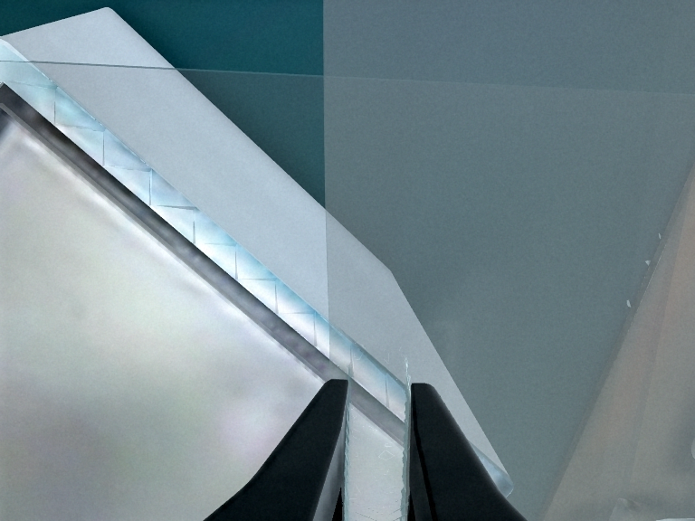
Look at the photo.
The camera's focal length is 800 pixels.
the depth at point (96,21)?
0.203 m
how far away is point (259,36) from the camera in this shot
0.253 m
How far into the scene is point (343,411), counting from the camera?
0.100 m
